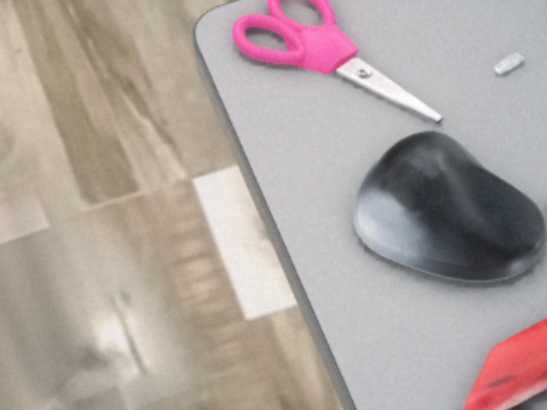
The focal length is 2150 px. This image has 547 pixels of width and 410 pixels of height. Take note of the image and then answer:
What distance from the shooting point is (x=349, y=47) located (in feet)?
4.082

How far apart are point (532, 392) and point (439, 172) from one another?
0.133 meters

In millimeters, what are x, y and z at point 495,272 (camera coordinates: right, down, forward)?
(117, 36, 1143)

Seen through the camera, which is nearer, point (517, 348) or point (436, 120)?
point (517, 348)

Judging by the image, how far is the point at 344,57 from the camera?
1.240 meters

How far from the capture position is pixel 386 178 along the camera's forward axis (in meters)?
1.162

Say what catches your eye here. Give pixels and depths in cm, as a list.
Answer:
- pink scissors (325,46): 124.5 cm
- red utility knife (522,359): 110.4 cm
- black computer mouse (477,227): 114.1 cm

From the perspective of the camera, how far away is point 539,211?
45.74 inches

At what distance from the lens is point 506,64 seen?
123.6 cm

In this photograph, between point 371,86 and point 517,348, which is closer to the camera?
point 517,348

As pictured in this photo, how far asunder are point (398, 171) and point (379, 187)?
0.013 meters

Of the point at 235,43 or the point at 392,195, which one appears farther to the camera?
the point at 235,43

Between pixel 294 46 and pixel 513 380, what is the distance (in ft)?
0.859

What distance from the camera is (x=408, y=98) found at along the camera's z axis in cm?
122.4

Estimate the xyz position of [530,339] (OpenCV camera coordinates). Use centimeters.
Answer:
(13.3, 6.9, 111.1)

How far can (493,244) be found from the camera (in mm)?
1140

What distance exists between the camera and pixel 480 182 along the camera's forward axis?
45.37 inches

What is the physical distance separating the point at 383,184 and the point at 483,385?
129 mm
